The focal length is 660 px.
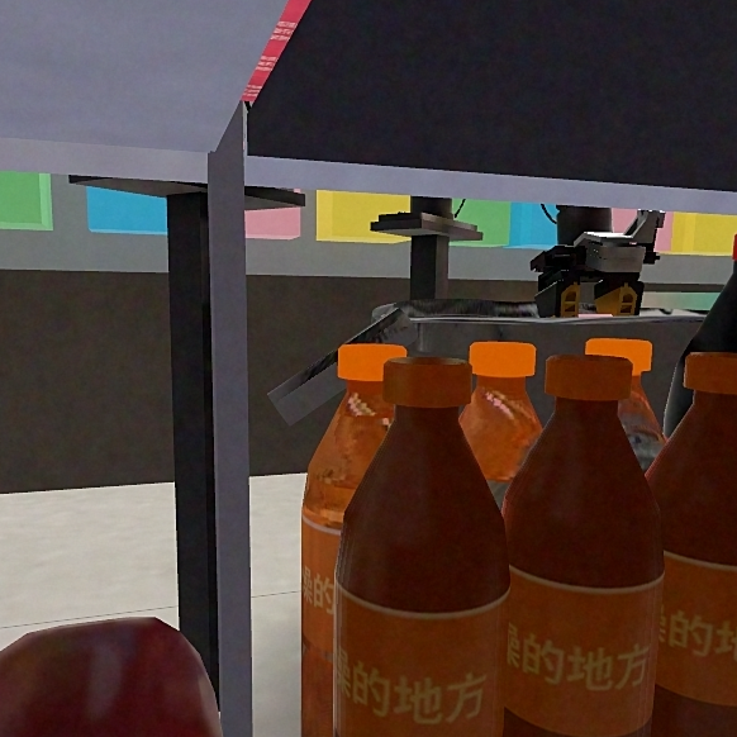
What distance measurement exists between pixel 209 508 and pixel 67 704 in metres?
0.357

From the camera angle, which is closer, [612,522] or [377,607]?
[377,607]

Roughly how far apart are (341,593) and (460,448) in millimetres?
80

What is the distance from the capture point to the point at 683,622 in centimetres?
31.9

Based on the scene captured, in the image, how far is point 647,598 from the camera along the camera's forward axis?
0.944 ft

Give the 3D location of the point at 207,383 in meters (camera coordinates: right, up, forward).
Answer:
(-0.147, -0.014, 0.598)

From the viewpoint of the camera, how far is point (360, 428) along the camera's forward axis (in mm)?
351

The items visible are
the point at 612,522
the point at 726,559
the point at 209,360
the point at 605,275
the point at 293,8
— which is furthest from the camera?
the point at 605,275

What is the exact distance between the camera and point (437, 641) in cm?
25.7

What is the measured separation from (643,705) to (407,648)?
12.3 centimetres

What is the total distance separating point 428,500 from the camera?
0.859ft

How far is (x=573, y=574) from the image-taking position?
283 mm

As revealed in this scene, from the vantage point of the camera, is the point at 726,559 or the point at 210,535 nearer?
the point at 726,559

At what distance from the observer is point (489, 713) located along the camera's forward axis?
0.272 meters

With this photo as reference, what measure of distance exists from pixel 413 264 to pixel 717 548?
28.51 inches

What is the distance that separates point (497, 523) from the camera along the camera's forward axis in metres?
0.274

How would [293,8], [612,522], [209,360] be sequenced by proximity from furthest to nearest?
1. [209,360]
2. [612,522]
3. [293,8]

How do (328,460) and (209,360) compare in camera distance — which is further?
(209,360)

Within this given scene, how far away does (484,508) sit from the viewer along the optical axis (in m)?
0.271

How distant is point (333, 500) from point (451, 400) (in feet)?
0.358

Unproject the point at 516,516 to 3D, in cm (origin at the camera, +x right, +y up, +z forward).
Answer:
(6.8, -6.8, 30.4)

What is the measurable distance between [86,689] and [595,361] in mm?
256

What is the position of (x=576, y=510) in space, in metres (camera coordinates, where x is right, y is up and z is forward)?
(0.090, -0.062, 0.285)
